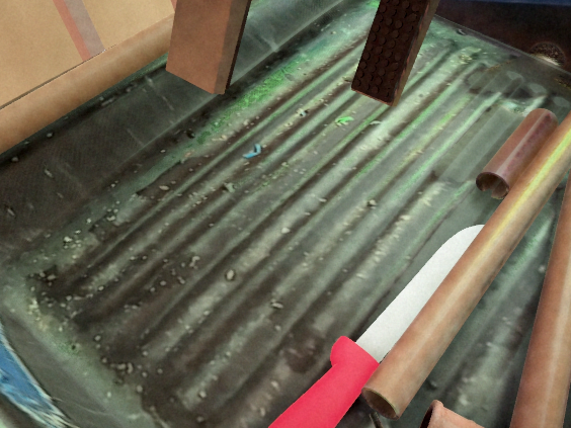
In terms of depth, which comes first from the camera: the short reddish pipe at (541, 125) or the surface at (485, 228)?
Pretty sure it's the surface at (485, 228).
Would you say the surface at (513, 232) lies more than 7.1 inches from where the camera is?
Yes.
Which sits closer to the camera, the surface at (83, 176) or the surface at (354, 67), in this frame?
Pretty sure it's the surface at (83, 176).
Say the depth of the surface at (188, 355). I need it in inches. Roughly is fine.
About 10 inches from the camera.
